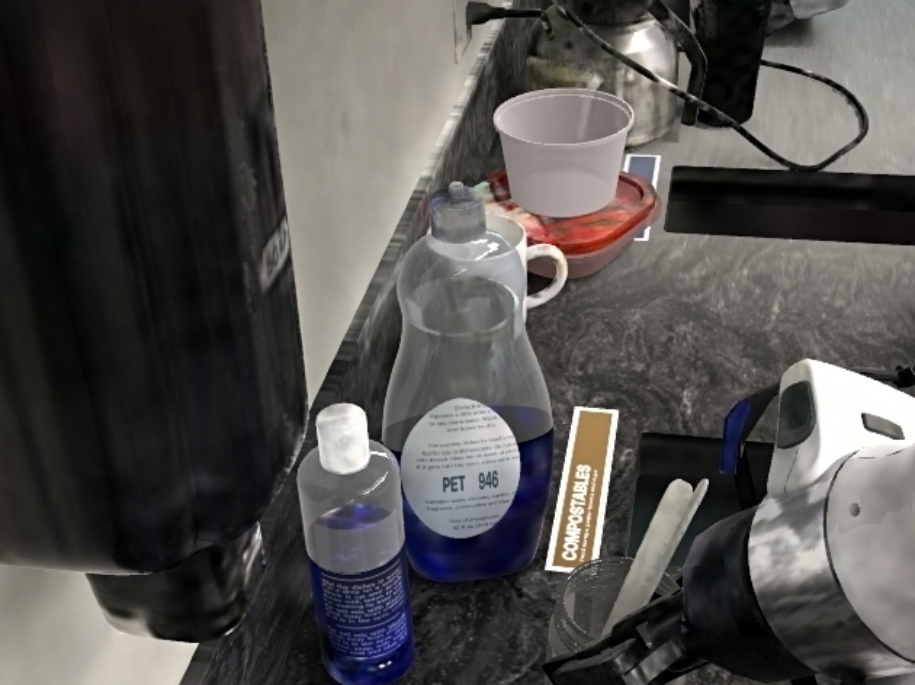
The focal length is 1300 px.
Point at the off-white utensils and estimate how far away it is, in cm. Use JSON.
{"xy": [655, 536], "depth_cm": 68.4}
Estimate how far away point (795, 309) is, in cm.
107.5
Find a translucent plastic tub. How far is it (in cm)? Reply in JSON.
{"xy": [538, 135], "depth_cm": 119.9}
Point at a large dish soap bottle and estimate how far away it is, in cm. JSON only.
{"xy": [488, 386], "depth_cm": 75.1}
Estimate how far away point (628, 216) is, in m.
1.126
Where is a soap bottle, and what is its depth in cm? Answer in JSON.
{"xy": [378, 591], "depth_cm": 72.1}
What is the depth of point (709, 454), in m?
0.952
